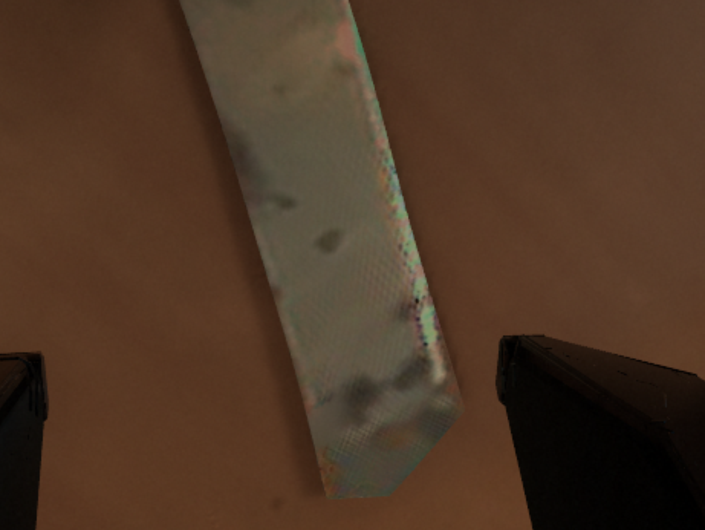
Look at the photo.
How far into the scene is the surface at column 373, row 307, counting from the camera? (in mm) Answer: 154
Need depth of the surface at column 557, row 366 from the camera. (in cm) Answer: 9.0
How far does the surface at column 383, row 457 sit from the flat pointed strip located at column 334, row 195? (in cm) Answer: 4.3
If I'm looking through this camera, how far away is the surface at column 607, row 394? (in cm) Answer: 8.1
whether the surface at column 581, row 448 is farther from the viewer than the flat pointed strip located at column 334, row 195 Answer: nope
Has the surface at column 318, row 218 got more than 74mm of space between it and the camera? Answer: yep
